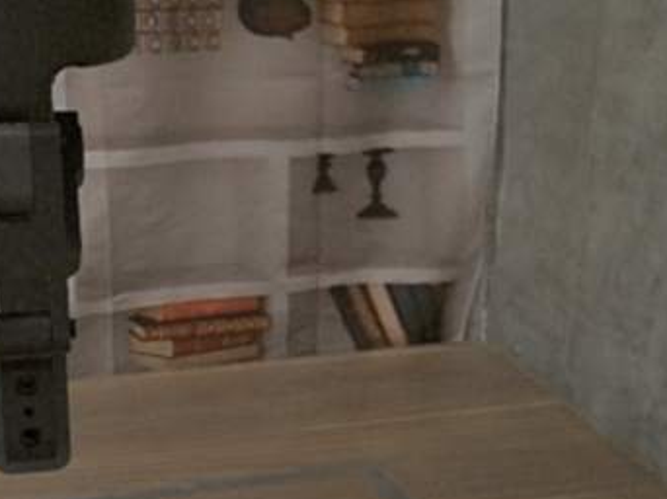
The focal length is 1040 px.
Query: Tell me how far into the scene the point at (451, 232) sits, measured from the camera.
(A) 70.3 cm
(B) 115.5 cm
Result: (B)
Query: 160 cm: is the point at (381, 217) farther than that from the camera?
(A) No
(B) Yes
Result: (A)
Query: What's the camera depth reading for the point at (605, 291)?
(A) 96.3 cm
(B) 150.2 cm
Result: (A)
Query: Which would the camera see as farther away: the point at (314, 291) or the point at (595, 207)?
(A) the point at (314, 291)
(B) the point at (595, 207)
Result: (A)
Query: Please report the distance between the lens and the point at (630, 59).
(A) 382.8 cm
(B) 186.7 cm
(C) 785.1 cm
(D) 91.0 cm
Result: (D)
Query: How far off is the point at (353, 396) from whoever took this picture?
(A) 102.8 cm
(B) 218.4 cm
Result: (A)
